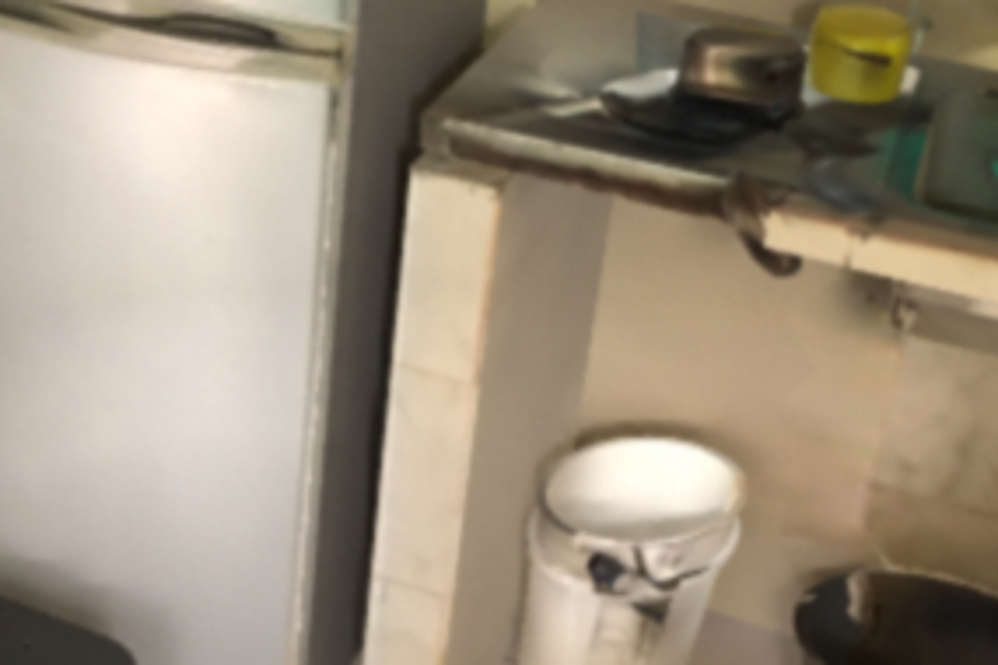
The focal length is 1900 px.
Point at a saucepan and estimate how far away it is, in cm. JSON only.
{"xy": [751, 82], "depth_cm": 223.6}
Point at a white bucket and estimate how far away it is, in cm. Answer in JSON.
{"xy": [604, 502], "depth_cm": 281.9}
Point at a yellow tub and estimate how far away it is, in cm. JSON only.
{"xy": [849, 33], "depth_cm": 234.5}
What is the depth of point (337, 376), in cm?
242.5
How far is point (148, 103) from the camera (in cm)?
222.8
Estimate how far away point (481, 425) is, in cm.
242.8
